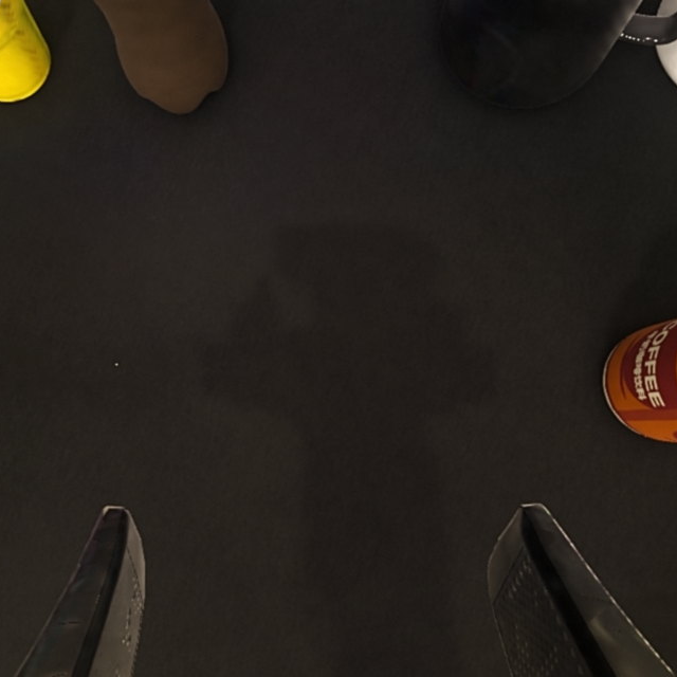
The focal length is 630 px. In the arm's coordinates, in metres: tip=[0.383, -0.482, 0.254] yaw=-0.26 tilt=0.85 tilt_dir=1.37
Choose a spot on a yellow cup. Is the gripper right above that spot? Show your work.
Yellow cup: pixel (22, 54)
Spot straight below the gripper: (311, 464)
Gap right in the image ≈ -0.159 m
Gap up in the image ≈ 0.227 m
Image right, in the arm's axes = (cos(yaw), sin(yaw)) = (cos(-0.26), sin(-0.26)) = (0.966, -0.257)
Image up, in the arm's axes = (-sin(yaw), cos(yaw)) = (0.257, 0.966)
Move = gap right · image right + gap up · image up = -0.159 · (0.966, -0.257) + 0.227 · (0.257, 0.966) = (-0.095, 0.260) m
New position = tip + move = (0.383, -0.482) + (-0.095, 0.260) = (0.288, -0.222) m
Distance to move = √((-0.095)² + 0.260²) = 0.277 m
Lined up (within 0.02 m)? 0.277 ≥ 0.02, so no
